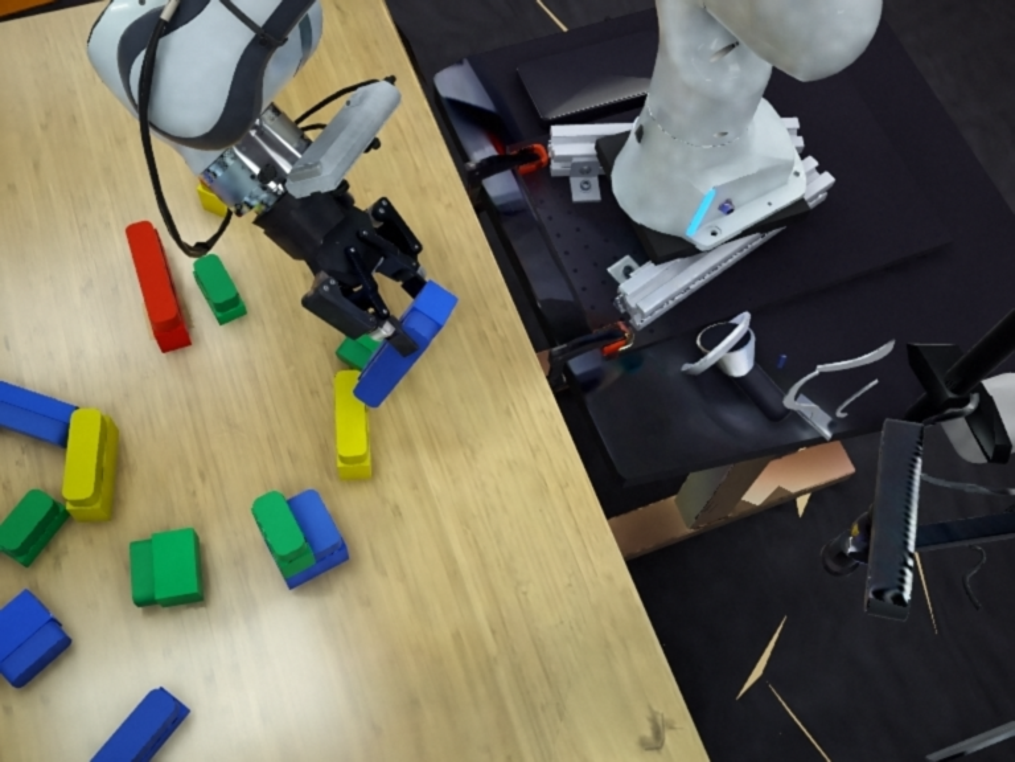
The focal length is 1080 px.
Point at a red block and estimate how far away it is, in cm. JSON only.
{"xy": [144, 242], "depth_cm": 111.1}
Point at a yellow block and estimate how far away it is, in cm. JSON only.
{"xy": [83, 445], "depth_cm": 101.1}
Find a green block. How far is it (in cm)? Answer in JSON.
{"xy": [272, 508], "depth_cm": 95.8}
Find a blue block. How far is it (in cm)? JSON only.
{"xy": [21, 640], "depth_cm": 95.6}
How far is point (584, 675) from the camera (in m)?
1.008
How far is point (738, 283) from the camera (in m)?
1.251
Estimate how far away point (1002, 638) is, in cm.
183.0
